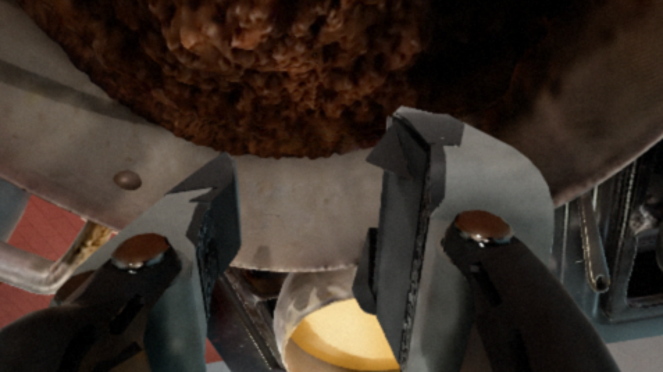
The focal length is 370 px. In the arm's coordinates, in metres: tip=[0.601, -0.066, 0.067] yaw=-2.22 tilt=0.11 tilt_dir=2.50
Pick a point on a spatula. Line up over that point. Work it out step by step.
Spatula: pixel (599, 267)
Where the gripper would land: (309, 80)
Offset right in the picture ≈ 0.301 m
Offset up in the picture ≈ -0.242 m
Picture right, in the arm's axes = (cos(yaw), sin(yaw)) = (cos(-2.22), sin(-2.22)) = (-0.605, -0.797)
Picture up, in the arm's axes = (-sin(yaw), cos(yaw)) = (0.797, -0.605)
Move = offset right × picture right + offset up × picture up = 0.301 × (-0.605, -0.797) + (-0.242) × (0.797, -0.605) = (-0.375, -0.093) m
New position = tip + move = (0.601, -0.066) + (-0.375, -0.093) = (0.226, -0.159) m
Length of the move = √((-0.375)² + (-0.093)²) = 0.386 m
Lined up already (within 0.02 m)? 0.386 ≥ 0.02, so no
